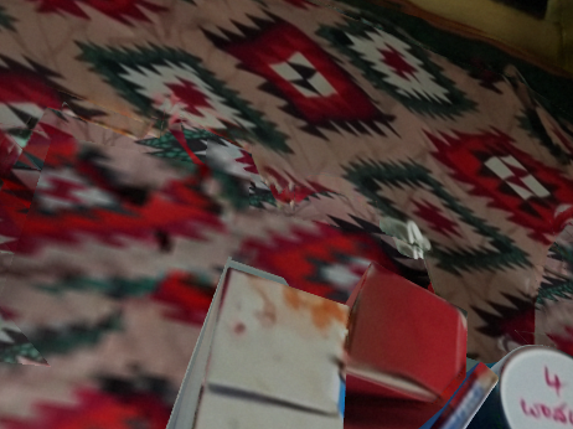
Query: Depth reading at the point at <485, 394>? Answer in inches. Number only.
Result: 13.3
Query: Find the distance between the point at <537, 384> and the camera. Answer in inches. Number only.
Result: 14.2
Query: Work out how far the point at <432, 381> is from the camera's viewpoint. Answer in inches. Number only.
Result: 13.4
Query: Is the point at <350, 351> in excess of 8 inches from the lens? Write 1 for yes and 0 for no.
Result: 1
Query: depth from camera for the point at <390, 401>
Answer in inches. Number only.
Result: 13.4
Query: What's the distance from my viewpoint to the point at <418, 424>? Answer in inches. Number only.
Result: 13.8
